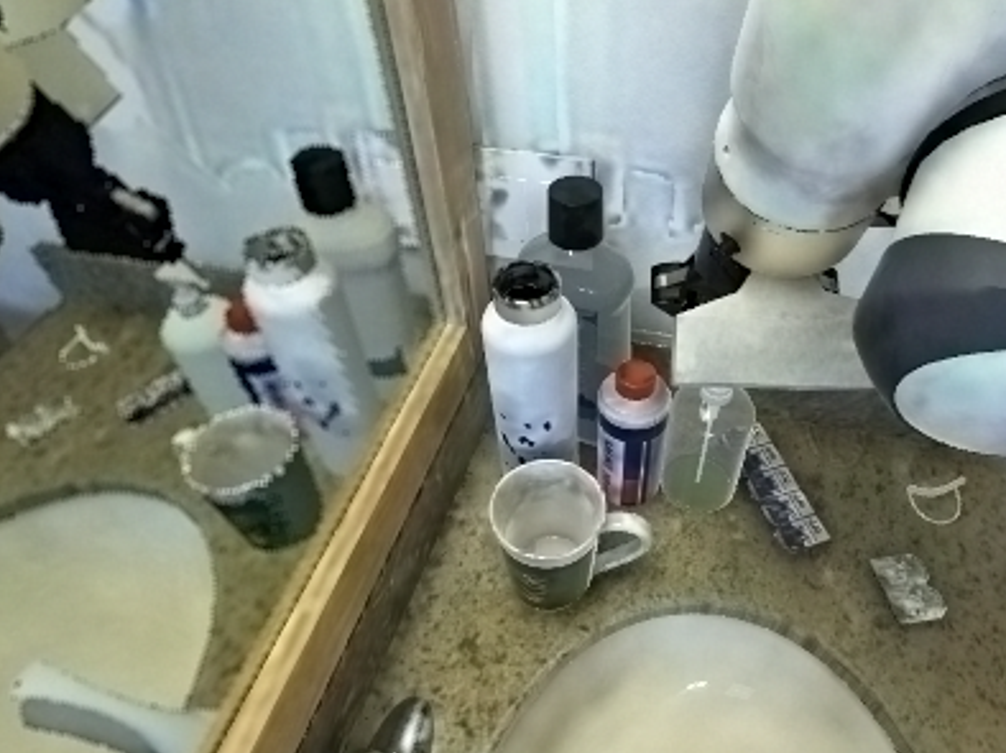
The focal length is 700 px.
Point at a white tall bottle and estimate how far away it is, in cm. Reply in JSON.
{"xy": [545, 320], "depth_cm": 49.7}
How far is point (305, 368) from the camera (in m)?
0.42
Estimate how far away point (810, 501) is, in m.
0.68
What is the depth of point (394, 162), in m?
0.48
